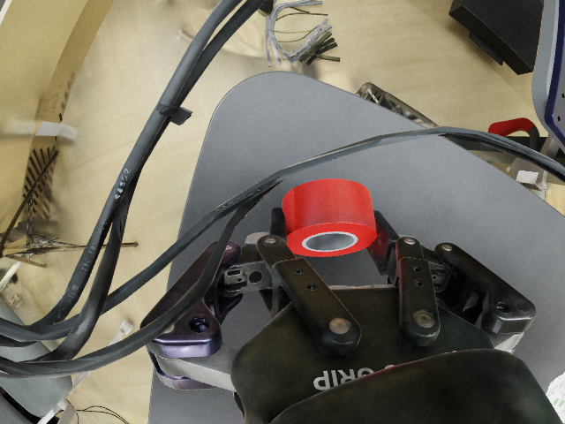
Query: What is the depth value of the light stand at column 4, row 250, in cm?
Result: 53.8
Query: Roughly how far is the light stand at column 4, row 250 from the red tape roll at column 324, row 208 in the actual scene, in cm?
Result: 88.2
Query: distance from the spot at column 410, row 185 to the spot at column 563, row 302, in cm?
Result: 32.3
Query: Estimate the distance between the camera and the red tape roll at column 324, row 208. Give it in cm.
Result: 13.7
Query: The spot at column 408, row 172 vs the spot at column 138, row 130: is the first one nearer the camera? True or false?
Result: true
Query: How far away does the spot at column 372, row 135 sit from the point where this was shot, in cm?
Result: 19.7
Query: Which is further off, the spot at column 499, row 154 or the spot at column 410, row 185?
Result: spot at column 499, row 154
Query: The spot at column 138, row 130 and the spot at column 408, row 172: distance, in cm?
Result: 91.3
